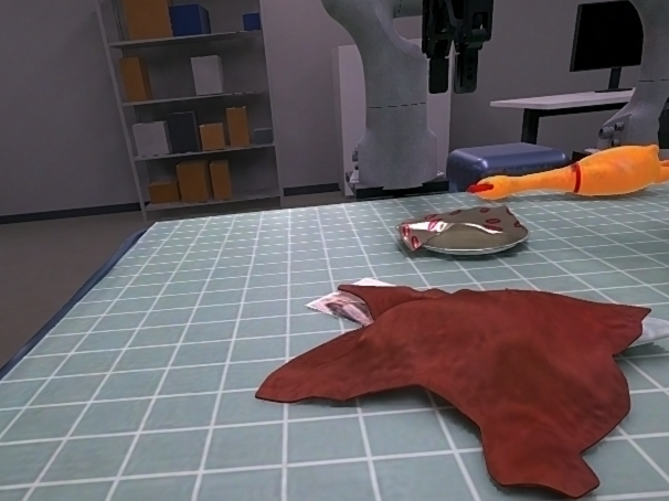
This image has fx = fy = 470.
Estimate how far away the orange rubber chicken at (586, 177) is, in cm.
71.1
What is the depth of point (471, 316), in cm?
31.4
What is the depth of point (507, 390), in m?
0.28
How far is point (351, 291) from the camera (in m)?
0.45
